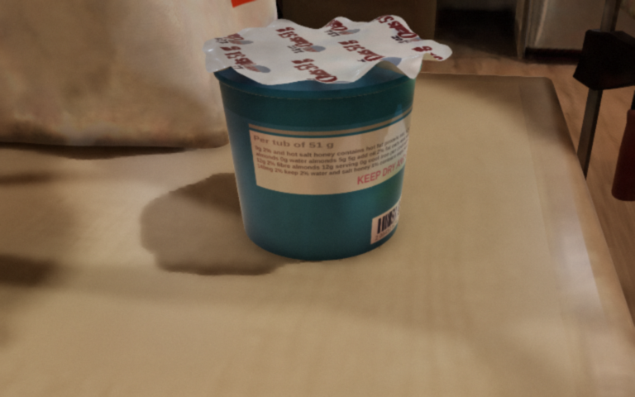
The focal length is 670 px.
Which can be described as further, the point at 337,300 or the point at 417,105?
the point at 417,105

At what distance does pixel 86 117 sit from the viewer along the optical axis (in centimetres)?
39.0

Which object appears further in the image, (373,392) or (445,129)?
(445,129)

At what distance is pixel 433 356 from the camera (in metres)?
0.23

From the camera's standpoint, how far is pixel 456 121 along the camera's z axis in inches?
16.95

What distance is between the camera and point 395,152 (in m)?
0.28

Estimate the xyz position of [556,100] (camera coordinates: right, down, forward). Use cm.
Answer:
(16.8, -6.9, 47.3)

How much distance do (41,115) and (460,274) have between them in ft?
0.86

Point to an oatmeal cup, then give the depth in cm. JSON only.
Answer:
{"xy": [313, 159], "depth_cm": 26.2}

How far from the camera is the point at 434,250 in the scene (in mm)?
294

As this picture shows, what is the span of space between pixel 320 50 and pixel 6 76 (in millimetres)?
203

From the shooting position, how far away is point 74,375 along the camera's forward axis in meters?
0.23

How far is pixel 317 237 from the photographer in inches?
11.08

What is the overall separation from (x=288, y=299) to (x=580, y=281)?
0.385 ft

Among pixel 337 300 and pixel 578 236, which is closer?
pixel 337 300

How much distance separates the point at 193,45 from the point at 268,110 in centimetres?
13.7

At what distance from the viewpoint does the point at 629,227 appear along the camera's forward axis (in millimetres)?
1827

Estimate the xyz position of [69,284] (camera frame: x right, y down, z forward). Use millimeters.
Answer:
(-102, 35, 277)
